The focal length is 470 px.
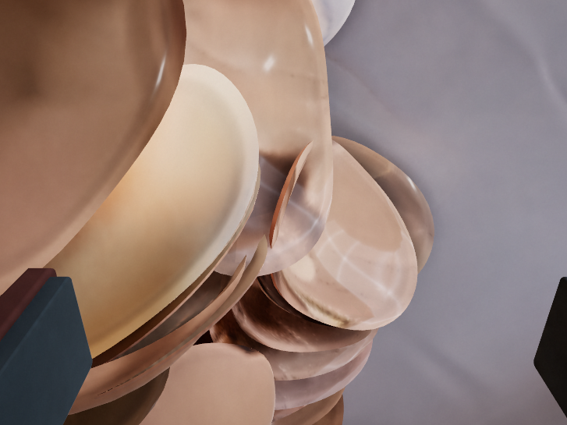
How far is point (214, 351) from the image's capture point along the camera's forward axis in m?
0.237

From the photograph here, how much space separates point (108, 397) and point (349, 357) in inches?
6.89

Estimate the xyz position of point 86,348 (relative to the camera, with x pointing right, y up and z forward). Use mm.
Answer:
(-34, -24, 81)

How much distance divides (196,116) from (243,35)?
0.061m

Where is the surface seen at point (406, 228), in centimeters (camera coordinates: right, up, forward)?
(8.2, -1.0, 30.9)

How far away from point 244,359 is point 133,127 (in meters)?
0.137

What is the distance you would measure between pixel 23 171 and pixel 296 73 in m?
0.127

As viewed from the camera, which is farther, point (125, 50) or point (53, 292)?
point (125, 50)

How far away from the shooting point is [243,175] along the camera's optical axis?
0.157m

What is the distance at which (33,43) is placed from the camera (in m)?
0.154

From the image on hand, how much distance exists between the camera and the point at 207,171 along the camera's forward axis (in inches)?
6.66

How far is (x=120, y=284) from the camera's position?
0.169 metres

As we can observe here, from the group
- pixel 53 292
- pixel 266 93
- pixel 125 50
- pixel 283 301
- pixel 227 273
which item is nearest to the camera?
pixel 53 292

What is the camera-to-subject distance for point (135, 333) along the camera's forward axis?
6.58 inches

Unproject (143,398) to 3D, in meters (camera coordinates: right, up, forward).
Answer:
(-0.064, -0.084, 0.213)

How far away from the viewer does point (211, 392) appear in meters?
0.233

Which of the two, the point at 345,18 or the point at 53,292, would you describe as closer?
the point at 53,292

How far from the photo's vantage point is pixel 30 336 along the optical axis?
63 mm

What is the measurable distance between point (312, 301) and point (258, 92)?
117mm

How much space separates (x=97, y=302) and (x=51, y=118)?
0.219 ft

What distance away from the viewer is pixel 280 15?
0.207 m

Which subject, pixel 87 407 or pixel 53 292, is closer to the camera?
pixel 53 292

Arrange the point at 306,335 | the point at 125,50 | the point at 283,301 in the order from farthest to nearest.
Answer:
the point at 306,335, the point at 283,301, the point at 125,50
